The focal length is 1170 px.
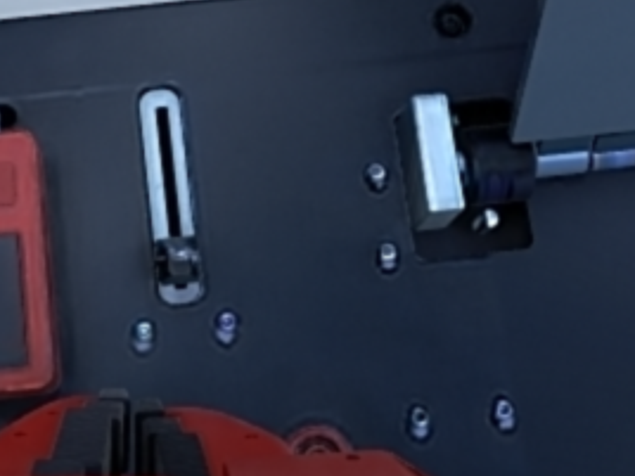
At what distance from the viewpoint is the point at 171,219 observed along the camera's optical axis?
232mm

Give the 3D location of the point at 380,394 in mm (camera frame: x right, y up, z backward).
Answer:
(12, -30, -227)

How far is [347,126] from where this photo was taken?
23.7cm

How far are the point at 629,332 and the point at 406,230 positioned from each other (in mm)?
47

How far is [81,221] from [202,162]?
1.06 inches

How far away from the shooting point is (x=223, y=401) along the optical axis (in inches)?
8.79

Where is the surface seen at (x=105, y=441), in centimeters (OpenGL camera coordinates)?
(-2.7, -2.6, -14.8)

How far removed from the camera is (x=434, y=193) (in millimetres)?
226

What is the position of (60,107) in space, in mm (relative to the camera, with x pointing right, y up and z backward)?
(-52, 26, -231)

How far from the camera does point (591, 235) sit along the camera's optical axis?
0.238m

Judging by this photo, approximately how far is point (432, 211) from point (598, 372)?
4.5 cm

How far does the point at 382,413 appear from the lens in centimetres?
22.6

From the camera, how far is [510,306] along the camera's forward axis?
0.765ft

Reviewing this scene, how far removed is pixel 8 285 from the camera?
0.209m

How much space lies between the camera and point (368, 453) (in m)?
0.121
